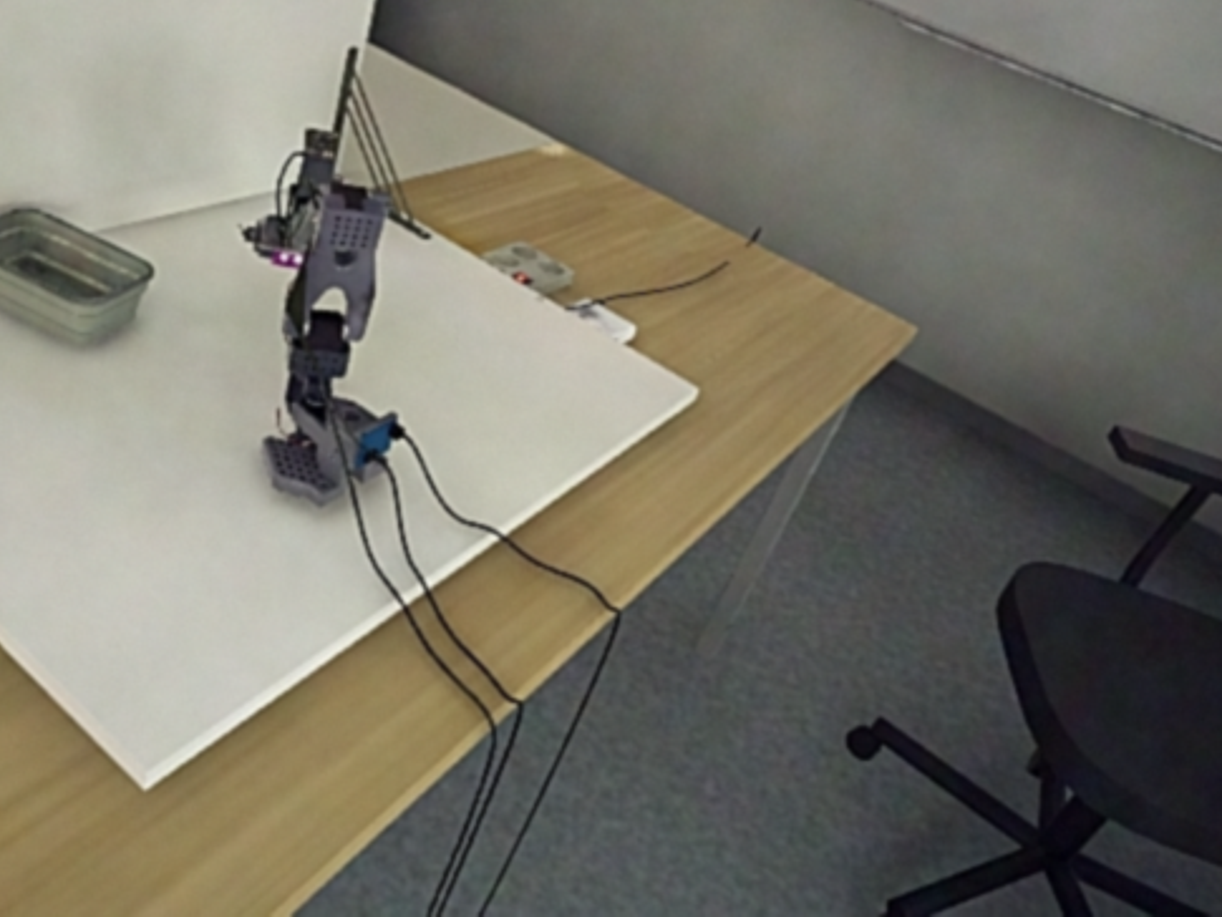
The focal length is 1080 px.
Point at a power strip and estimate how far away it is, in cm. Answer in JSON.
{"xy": [548, 270], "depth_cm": 148.5}
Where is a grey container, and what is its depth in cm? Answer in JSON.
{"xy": [97, 278], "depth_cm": 110.8}
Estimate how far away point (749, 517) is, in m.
2.441
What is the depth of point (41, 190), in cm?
114.3
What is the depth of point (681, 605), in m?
2.129
